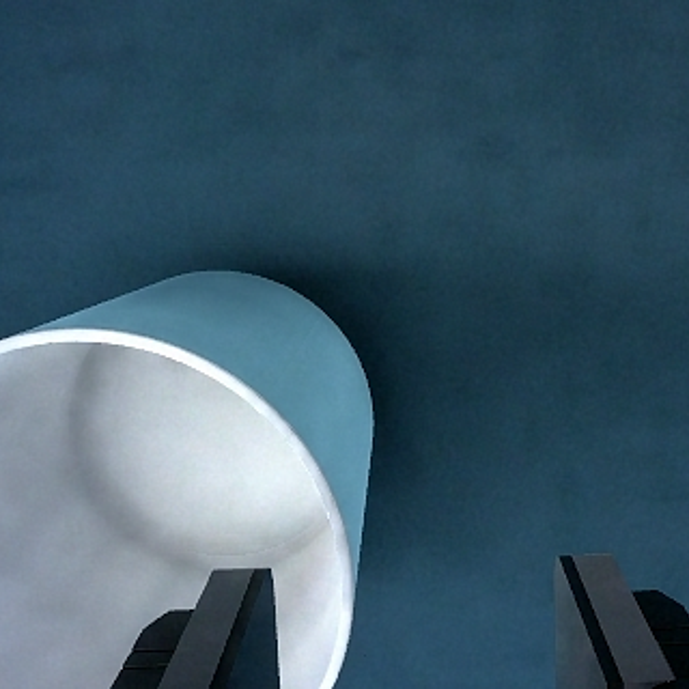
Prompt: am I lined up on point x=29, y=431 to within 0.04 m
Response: Nope

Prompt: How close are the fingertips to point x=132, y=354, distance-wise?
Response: The straight-line distance between the gripper tips and point x=132, y=354 is 0.154 m.

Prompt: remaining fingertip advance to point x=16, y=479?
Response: Along where the gripper points, the separation between its tips and point x=16, y=479 is 0.105 m.

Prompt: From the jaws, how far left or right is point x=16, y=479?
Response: Laterally, point x=16, y=479 lies away from the gripper tips by 0.081 m to the left.

